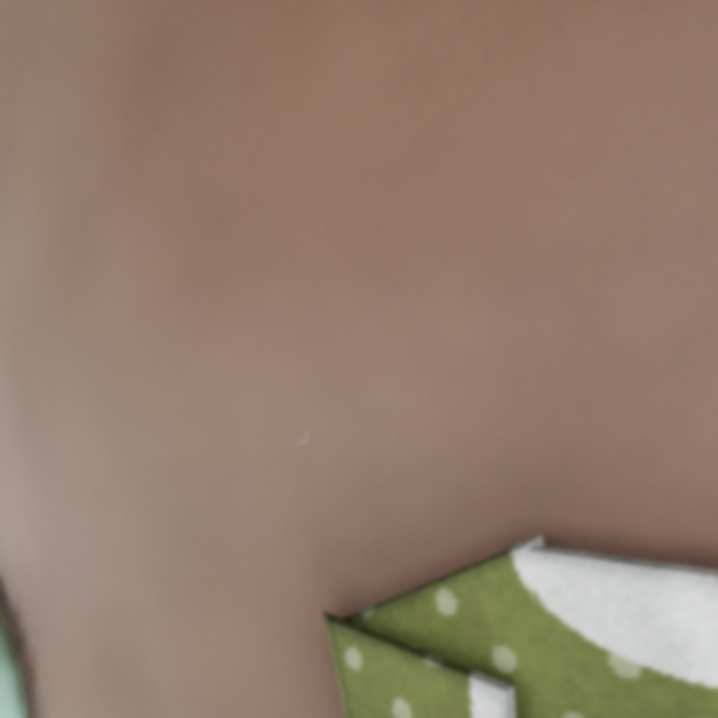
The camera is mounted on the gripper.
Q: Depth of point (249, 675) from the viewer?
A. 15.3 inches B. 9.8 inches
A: B
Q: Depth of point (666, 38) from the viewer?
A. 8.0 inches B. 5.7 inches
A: B
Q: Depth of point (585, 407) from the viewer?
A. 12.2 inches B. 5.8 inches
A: B
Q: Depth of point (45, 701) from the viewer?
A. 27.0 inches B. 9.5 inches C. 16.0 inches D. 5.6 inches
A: C
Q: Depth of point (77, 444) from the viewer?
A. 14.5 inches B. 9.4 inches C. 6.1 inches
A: A
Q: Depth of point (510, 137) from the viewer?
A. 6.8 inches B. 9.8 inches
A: A
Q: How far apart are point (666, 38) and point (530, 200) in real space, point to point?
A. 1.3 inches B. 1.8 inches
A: B
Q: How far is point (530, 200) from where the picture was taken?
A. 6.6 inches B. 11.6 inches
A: A
